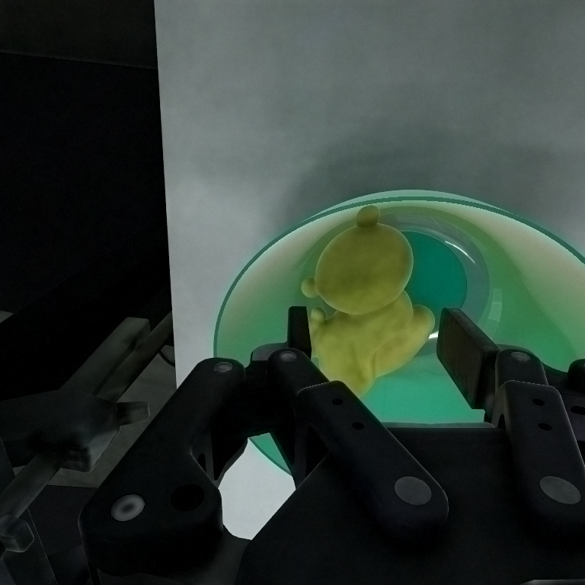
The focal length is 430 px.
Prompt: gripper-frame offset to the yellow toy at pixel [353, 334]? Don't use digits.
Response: zero centimetres to the left, then two centimetres down, then three centimetres forward

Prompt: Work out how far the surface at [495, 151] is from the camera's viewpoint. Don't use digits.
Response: twenty centimetres

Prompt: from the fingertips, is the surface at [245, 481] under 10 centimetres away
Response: no

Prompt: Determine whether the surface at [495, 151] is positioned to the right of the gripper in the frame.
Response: yes

